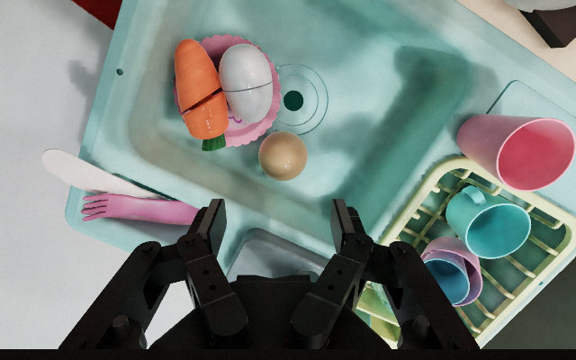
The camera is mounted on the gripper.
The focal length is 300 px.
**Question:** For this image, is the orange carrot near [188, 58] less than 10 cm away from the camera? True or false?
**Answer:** False.

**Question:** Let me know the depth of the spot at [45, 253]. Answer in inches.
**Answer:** ~14.7 in.

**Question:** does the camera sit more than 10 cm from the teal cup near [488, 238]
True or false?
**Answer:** True.

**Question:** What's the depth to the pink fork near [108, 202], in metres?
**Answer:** ~0.230 m.

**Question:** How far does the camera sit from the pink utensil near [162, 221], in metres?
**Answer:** ~0.261 m.

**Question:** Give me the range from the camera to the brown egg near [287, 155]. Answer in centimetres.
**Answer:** ~24.1 cm.

